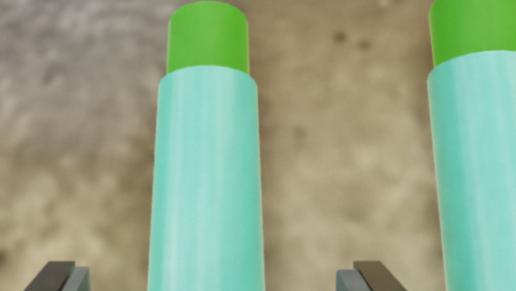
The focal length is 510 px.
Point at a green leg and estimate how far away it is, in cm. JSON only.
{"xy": [223, 236], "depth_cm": 9.5}
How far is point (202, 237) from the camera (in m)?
0.095
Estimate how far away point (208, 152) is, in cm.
10.2
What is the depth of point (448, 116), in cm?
10.4
